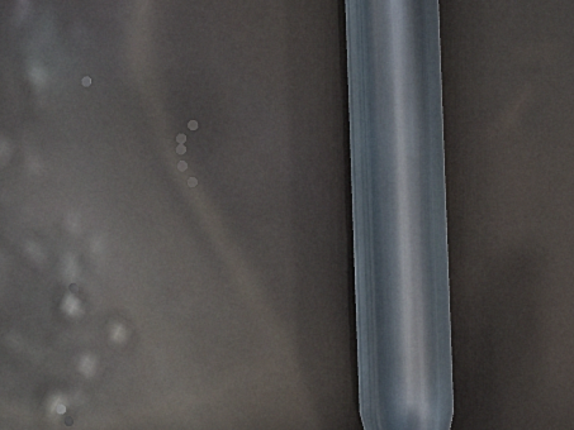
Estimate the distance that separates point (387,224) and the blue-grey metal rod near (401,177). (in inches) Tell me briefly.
Between point (387,224) and the blue-grey metal rod near (401,177), the distance is 0.3 in.
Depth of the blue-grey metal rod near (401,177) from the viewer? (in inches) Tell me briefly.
The blue-grey metal rod near (401,177) appears at a camera distance of 5.2 in.
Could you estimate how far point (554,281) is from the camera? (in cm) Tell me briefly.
Along the camera's viewing axis, point (554,281) is 14.3 cm out.
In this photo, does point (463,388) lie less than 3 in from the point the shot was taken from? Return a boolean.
False
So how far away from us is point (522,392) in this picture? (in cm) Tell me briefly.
Along the camera's viewing axis, point (522,392) is 14.4 cm out.
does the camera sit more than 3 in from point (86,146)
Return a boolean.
True
